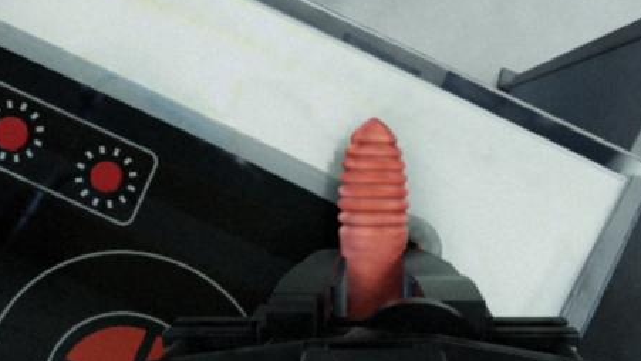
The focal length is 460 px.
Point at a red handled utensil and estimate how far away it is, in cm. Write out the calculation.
Pixel: (387, 233)
Endpoints: (338, 216), (408, 216)
Size in the image = 408 − 338 = 70 px
True size ≈ 2.3 cm
Distance = focal length × true size / size in the image = 460 × 2.3 / 70 = 15.1 cm
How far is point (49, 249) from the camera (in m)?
0.17
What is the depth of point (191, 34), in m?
0.17
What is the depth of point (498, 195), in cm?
17.0
